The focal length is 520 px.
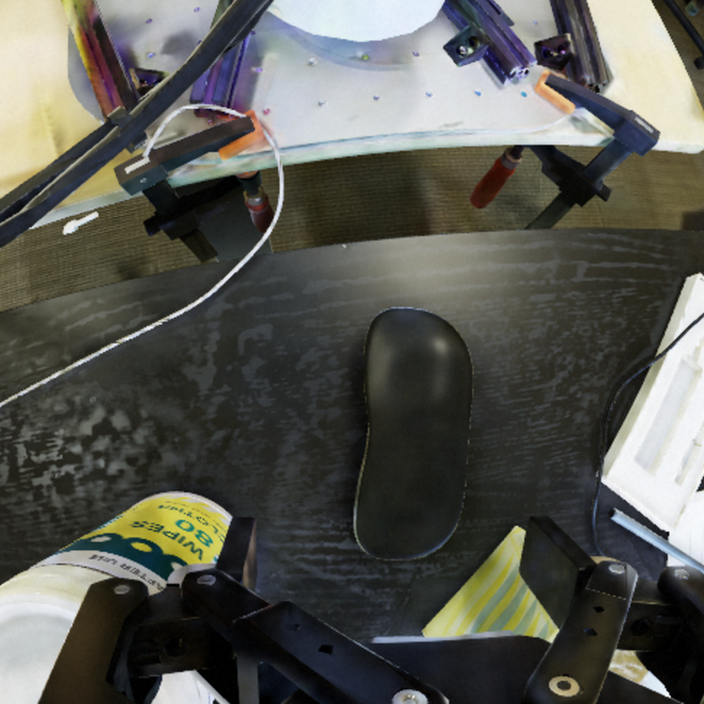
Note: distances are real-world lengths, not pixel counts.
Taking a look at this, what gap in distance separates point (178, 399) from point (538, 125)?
0.344 meters

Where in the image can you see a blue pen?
(613,513)

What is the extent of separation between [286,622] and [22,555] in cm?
36.9

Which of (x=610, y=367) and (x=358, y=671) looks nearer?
(x=358, y=671)

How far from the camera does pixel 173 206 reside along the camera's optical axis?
14.94 inches

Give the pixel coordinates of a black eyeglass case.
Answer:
(426,359)

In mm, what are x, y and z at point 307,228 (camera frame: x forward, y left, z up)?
(1120, 94, 275)

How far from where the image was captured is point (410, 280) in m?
0.376

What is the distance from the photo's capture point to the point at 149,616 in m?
0.093

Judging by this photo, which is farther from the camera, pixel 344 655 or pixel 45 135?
pixel 45 135

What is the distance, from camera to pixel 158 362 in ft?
1.163

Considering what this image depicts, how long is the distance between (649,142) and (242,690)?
0.442 m

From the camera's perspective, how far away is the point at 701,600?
0.304 feet

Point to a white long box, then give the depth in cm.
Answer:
[681,433], 37.0 cm

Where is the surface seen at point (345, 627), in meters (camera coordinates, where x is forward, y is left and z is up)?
(0.346, 0.002, -0.205)

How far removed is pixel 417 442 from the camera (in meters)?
0.318

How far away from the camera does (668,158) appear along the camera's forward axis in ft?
4.068

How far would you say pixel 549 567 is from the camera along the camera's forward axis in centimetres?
13.4

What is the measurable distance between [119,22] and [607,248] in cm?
44.5
